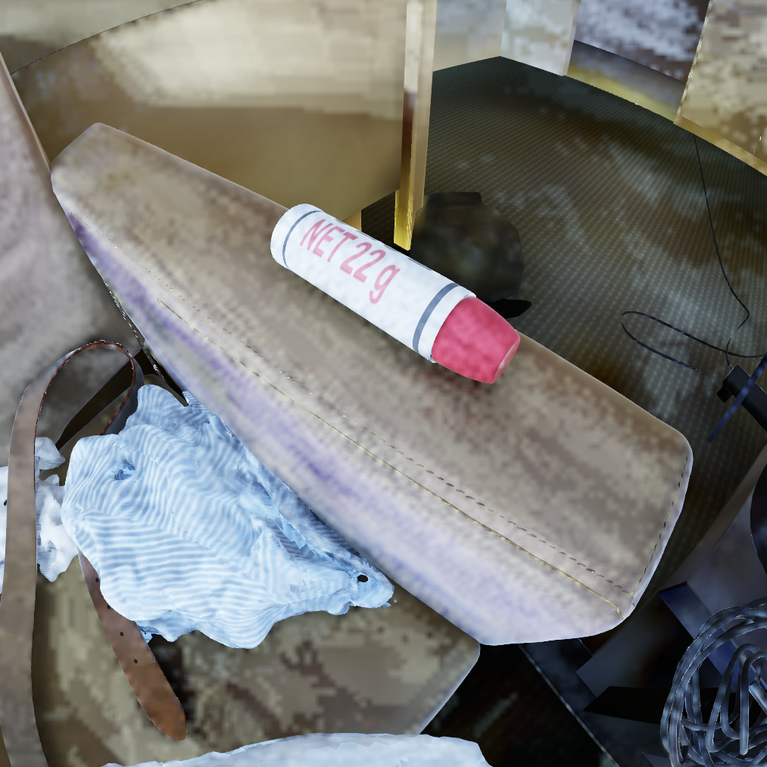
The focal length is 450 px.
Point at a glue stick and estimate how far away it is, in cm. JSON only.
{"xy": [332, 252], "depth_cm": 19.9}
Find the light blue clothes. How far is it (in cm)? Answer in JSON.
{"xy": [203, 520], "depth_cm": 30.3}
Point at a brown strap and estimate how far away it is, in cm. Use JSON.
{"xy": [25, 545], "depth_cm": 29.1}
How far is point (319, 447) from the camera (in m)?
0.205
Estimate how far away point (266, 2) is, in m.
0.581
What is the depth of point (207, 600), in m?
0.267
